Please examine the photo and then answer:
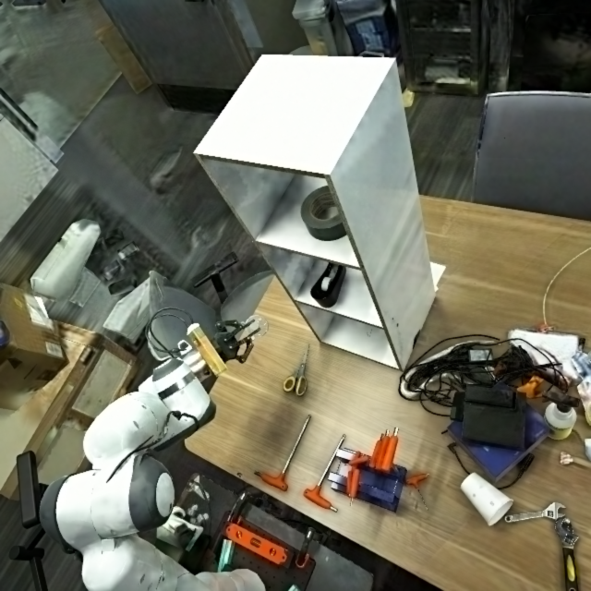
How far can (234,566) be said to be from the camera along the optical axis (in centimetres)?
134.7

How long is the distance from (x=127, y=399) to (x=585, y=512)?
1.146 m

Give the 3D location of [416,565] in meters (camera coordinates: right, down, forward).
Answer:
(0.318, 0.713, 1.288)

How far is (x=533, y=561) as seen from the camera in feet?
3.978

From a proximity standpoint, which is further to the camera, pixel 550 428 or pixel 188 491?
pixel 188 491

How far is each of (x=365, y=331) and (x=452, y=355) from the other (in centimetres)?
29.5

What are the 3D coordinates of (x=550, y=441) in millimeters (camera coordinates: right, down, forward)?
(696, 399, 1330)

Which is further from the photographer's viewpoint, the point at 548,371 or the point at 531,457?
the point at 548,371

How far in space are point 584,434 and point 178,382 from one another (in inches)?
42.51

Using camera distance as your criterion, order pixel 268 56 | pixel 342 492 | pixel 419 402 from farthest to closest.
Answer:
pixel 419 402, pixel 342 492, pixel 268 56

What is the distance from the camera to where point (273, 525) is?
4.521ft

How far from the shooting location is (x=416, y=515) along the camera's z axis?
134.6 centimetres

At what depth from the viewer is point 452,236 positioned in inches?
68.87

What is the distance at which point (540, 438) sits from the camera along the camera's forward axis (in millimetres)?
1280

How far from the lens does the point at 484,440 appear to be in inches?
50.15

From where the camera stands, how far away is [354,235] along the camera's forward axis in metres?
0.969

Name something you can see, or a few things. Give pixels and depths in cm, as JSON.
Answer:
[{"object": "tangled black cables", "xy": [464, 363], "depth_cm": 147.3}, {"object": "blue box", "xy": [504, 458], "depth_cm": 127.1}, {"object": "white paper cup", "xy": [486, 498], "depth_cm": 124.5}, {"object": "white cabinet", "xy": [321, 108], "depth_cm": 91.3}]

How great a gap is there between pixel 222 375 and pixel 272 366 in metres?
0.197
